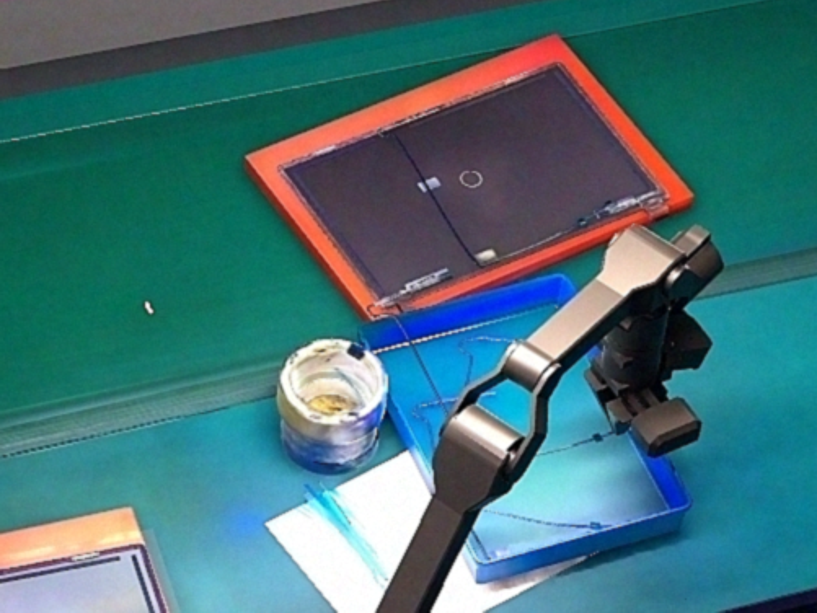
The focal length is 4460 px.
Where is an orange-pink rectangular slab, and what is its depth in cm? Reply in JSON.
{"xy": [317, 245], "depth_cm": 472.6}
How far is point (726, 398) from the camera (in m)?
4.672
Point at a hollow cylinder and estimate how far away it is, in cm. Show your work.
Location: (369, 364)
Endpoints: (277, 391), (387, 391)
Size in the image = 387 - 277 = 110 px
True size ≈ 11.2 cm
Depth = focal length * true size / size in the image = 4460 * 11.2 / 110 = 454.1 cm
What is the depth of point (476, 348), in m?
4.674
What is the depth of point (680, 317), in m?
4.418
